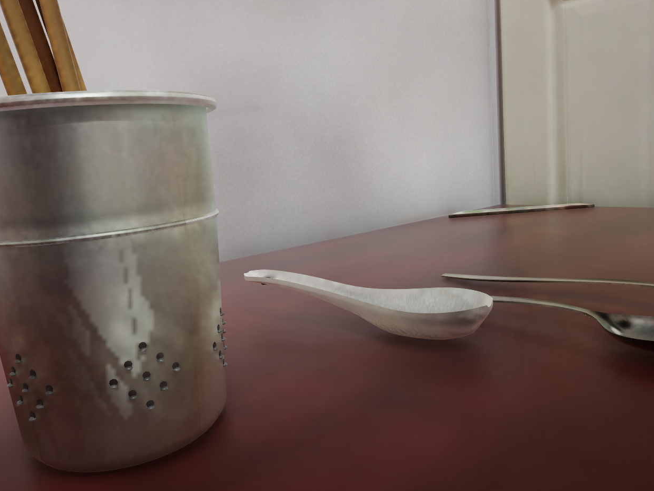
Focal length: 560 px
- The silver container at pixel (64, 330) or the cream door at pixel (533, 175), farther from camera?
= cream door
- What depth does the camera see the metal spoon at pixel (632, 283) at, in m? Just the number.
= 0.288
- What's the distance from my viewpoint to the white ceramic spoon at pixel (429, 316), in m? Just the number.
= 0.245
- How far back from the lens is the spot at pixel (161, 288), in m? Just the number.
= 0.168
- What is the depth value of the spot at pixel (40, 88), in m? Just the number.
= 0.210
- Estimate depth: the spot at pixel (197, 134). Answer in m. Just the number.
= 0.179
